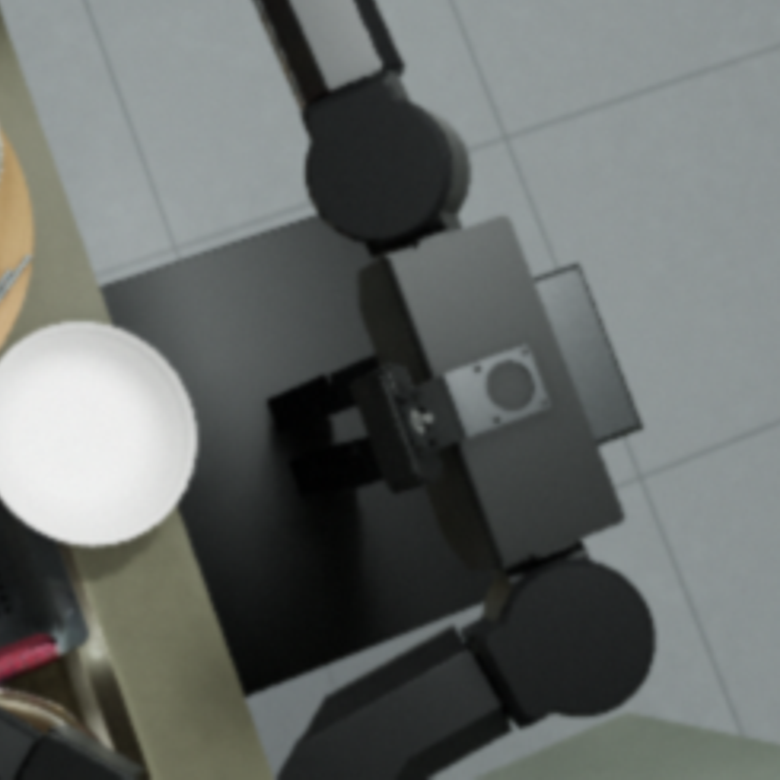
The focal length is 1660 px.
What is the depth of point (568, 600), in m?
1.29
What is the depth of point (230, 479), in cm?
234.5
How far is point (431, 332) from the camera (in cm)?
131.1
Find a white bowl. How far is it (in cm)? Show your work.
Position in the image: (113, 440)
Endpoints: (87, 321), (87, 543)
Size in the image = 543 - 321 = 222 px
Physical size ≈ 21.3 cm
Distance from the camera = focal length × physical size / size in the image = 1660 × 21.3 / 222 = 159.3 cm
